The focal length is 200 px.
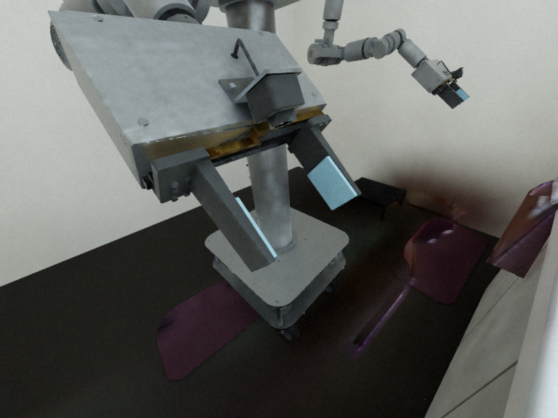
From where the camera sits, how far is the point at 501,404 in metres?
0.30

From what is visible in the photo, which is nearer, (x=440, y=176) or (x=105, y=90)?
(x=105, y=90)

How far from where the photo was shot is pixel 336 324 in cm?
106.7

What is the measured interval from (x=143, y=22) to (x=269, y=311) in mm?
953

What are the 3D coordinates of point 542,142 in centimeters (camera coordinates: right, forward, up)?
(149.0, 115.3, 37.6)

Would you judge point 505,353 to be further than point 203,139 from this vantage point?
Yes

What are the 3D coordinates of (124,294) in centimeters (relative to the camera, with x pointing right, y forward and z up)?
(-100.5, 132.7, -55.6)

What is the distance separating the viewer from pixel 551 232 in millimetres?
384

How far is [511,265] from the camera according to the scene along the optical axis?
546 millimetres

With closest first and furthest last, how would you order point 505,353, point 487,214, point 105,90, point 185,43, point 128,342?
point 105,90 → point 185,43 → point 505,353 → point 128,342 → point 487,214

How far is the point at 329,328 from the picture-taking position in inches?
41.39

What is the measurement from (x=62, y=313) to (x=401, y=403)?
1.86 meters

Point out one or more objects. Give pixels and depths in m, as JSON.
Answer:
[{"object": "low dark stool", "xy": [386, 198], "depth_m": 1.750}, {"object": "dark purple slab", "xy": [439, 271], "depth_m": 1.276}]

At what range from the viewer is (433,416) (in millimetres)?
592

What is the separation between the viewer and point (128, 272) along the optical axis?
1481mm

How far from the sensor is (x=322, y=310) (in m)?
1.13

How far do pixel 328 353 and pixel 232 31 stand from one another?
1.18 metres

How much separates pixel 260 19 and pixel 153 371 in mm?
1431
